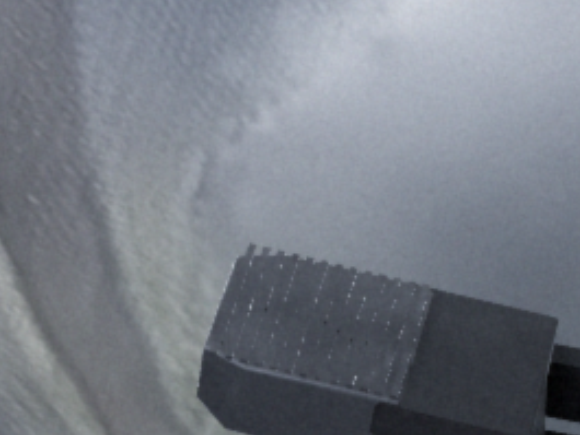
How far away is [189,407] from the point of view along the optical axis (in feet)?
1.935

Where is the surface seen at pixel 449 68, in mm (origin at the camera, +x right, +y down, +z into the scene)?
(31, -28, 684)

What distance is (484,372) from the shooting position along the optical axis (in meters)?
0.328

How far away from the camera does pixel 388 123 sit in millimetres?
671

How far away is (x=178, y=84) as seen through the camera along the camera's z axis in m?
0.646

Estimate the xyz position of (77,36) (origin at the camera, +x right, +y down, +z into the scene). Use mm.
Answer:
(-38, -32, 635)

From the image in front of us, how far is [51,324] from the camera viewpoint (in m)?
0.581

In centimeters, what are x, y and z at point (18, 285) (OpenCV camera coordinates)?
(-4.4, 1.1, 58.3)

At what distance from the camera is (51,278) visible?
59.1cm

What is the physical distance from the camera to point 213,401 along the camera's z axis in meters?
0.328

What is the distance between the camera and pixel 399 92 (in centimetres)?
67.6

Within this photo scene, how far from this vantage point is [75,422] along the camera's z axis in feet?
1.849
